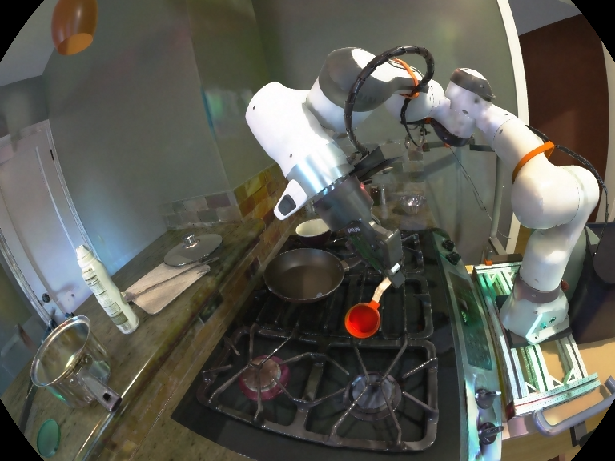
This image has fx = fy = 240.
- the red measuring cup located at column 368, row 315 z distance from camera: 14.2 in
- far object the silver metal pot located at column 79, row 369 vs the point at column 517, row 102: The point at column 517, row 102
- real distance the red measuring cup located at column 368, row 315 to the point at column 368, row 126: 34.8 in
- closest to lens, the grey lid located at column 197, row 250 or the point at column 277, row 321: The point at column 277, row 321
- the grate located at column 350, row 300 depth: 22.3 in
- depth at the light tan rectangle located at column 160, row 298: 18.0 in
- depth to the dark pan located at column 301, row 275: 25.0 in
